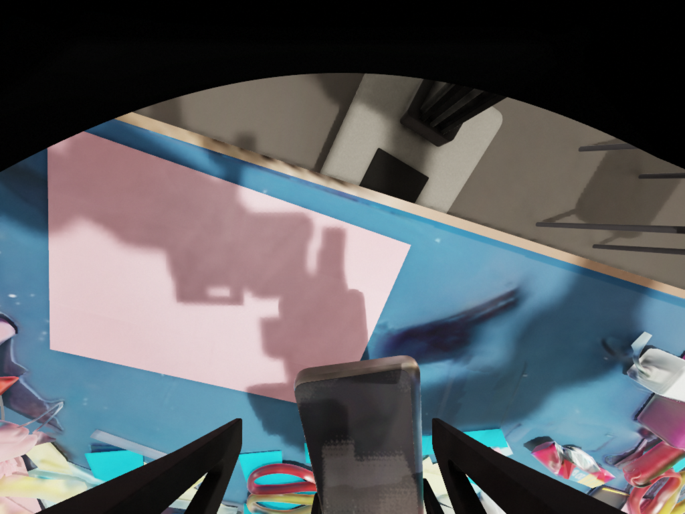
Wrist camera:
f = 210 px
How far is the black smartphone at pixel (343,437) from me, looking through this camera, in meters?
0.135 meters

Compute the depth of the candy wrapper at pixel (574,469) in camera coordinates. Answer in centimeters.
26.7 centimeters

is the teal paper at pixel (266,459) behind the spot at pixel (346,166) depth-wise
No

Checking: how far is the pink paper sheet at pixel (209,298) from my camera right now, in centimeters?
19.6 centimeters

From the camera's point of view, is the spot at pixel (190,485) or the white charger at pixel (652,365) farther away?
The white charger at pixel (652,365)

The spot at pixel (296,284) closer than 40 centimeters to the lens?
Yes

